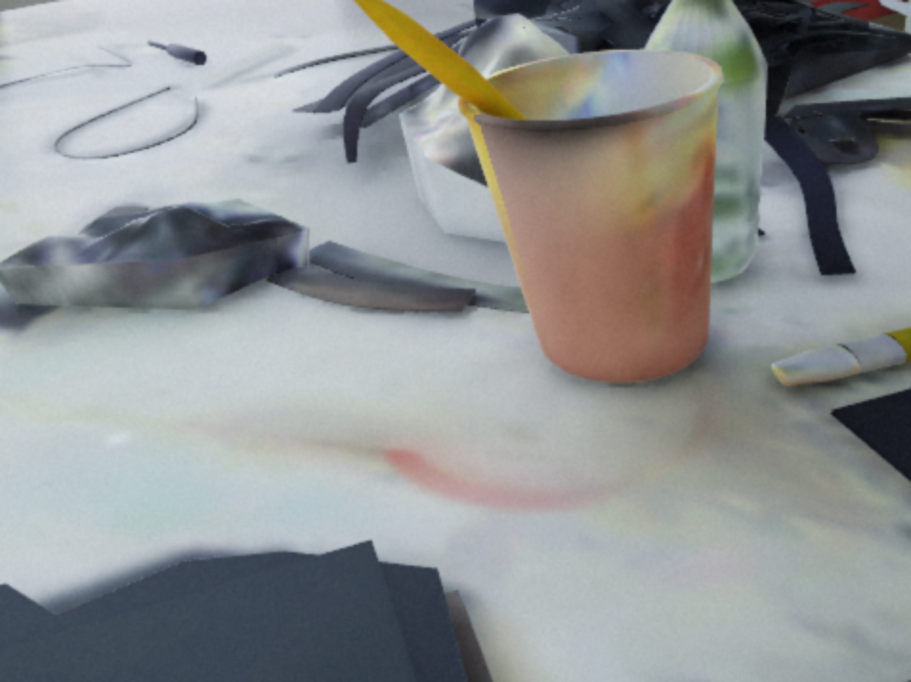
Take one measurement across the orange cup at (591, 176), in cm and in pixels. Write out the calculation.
Actual size: about 16.4 cm
Endpoints: (591, 52), (591, 380)
Apparent size = 380 - 52 = 328 px
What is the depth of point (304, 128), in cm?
90.8
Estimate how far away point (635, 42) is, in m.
0.655
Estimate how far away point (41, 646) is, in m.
0.296
